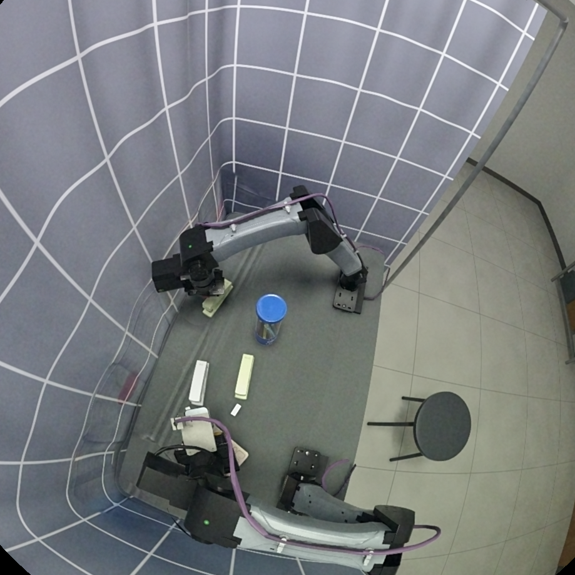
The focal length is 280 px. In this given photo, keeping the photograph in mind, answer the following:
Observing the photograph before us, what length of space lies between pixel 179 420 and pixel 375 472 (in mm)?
1366

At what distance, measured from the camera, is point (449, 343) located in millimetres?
1646

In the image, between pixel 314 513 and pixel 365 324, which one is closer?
pixel 314 513

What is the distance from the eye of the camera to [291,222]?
1.541ft

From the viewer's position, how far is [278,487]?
586 mm

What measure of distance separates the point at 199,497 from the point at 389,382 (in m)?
1.465

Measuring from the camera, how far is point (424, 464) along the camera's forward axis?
1.257 meters

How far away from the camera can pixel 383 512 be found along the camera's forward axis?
27.3 centimetres

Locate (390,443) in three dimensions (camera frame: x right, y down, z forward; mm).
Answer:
(573, 891, 1315)

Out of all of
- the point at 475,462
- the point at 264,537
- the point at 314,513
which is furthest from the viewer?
the point at 475,462

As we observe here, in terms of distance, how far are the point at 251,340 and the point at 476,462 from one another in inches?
69.06

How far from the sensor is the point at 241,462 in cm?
60.0

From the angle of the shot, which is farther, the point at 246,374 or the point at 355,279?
the point at 355,279

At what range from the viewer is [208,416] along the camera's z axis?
15.94 inches

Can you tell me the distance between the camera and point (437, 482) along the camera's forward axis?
120.1 centimetres

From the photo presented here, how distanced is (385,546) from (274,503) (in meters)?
0.466

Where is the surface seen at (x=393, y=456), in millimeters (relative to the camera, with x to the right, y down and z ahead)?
(590, 965, 1279)
